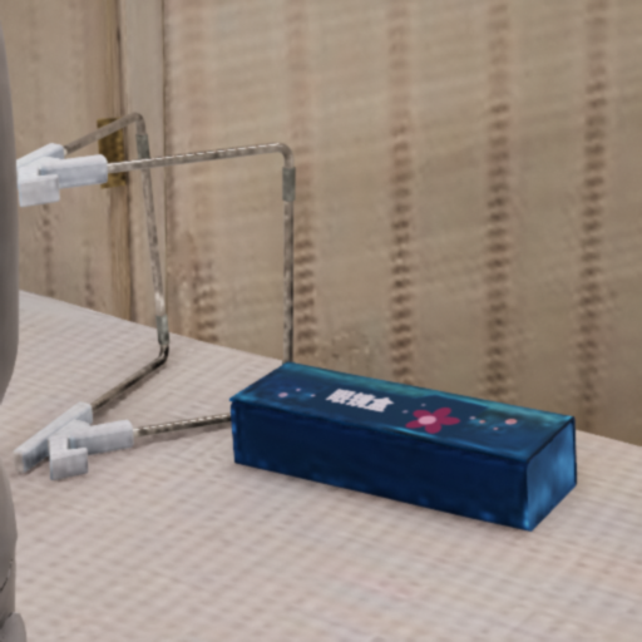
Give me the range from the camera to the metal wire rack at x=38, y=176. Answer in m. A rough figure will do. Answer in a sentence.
From the lens, the metal wire rack at x=38, y=176 is about 0.87 m away.

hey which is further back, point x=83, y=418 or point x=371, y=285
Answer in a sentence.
Checking point x=83, y=418 against point x=371, y=285, the farther from the camera turns out to be point x=371, y=285.

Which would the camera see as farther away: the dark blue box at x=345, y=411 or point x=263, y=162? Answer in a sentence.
Measured from the camera, the farther of the dark blue box at x=345, y=411 and point x=263, y=162 is point x=263, y=162.

